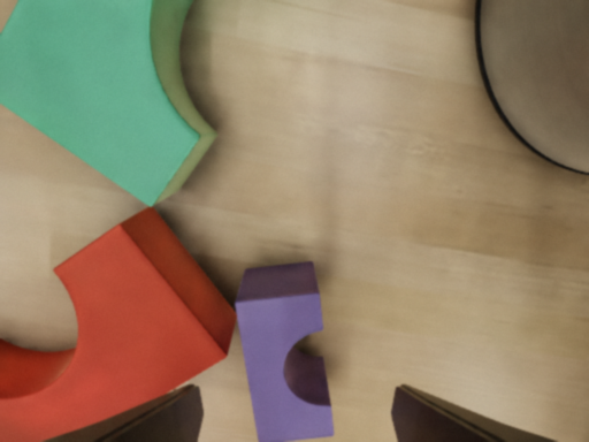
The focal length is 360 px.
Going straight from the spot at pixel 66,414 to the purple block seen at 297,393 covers 106 mm.
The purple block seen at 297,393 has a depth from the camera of 165 mm.
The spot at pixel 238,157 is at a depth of 172 mm.
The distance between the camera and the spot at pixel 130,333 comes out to 155 mm.
